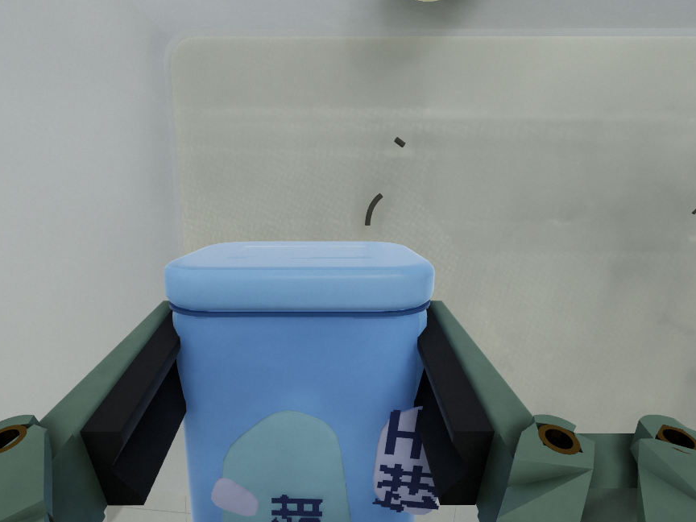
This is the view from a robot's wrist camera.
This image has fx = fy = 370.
> What's the depth to point (x=276, y=313), in centimeters? Answer in JSON.
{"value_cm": 8.9}
> Distance of point (x=354, y=250) from the lens, in centimeters? Answer in JSON.
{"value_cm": 11.9}
> Give the depth of point (x=112, y=406) relative to the camera. In centimeters, please. Answer in JSON.
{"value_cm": 7.0}
> how far away is point (x=310, y=366) from the camera in this shot
In centimeters, please. Answer in JSON.
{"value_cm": 9.3}
> Need depth of point (x=155, y=432) from the camera. In centimeters, please. Answer in JSON.
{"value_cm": 8.3}
